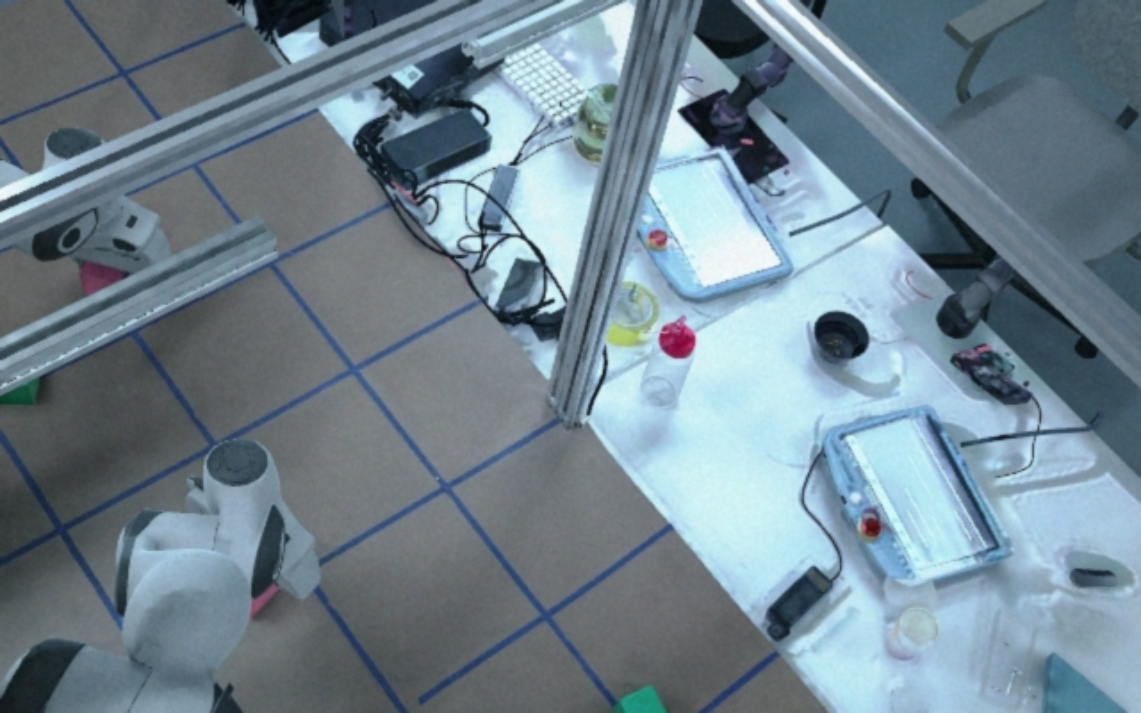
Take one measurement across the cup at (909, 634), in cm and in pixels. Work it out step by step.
Physical size ≈ 9.3 cm
Edges: (889, 655), (932, 613)
Size in pixels = √((932 - 889)² + (655 - 613)²) = 60 px
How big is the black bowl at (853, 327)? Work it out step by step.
Physical size ≈ 9.2 cm
Edges: (827, 312), (851, 359)
Size in pixels = √((851 - 827)² + (359 - 312)²) = 53 px
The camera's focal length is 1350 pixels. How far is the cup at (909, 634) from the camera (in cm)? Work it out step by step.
Depth = focal length × physical size / size in pixels = 1350 × 9.3 / 60 = 209.3 cm
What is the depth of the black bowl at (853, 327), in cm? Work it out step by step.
Depth = focal length × physical size / size in pixels = 1350 × 9.2 / 53 = 234.3 cm
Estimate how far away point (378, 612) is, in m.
1.867
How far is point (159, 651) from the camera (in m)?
1.199
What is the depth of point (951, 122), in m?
3.037
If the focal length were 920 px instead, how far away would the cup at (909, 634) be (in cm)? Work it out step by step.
Depth = focal length × physical size / size in pixels = 920 × 9.3 / 60 = 142.6 cm
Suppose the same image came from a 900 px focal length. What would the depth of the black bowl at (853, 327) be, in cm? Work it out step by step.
Depth = focal length × physical size / size in pixels = 900 × 9.2 / 53 = 156.2 cm
